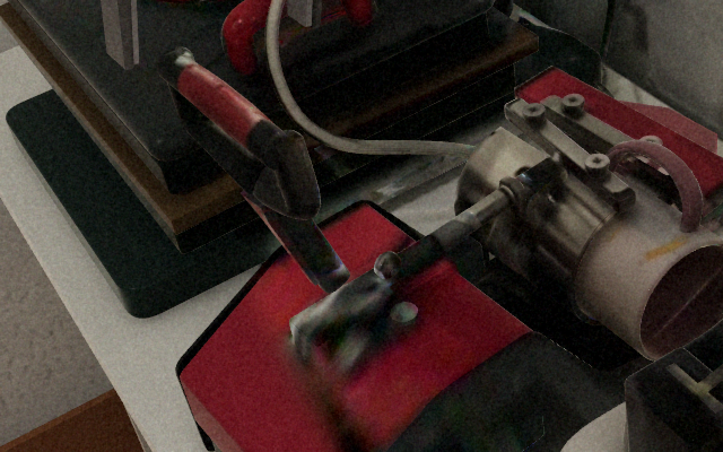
| pixel (301,145) depth from viewpoint | 57 centimeters |
| measured distance pixel (444,307) to pixel (301,145) | 19 centimeters |
| distance from camera to pixel (254,377) | 74 centimeters |
| estimated depth of pixel (705,203) | 73 centimeters |
| depth of pixel (629,251) | 73 centimeters |
| farther from camera (pixel (75,106) vs pixel (444,307)) | Pixel (75,106) |
| estimated depth of pixel (104,141) | 92 centimeters |
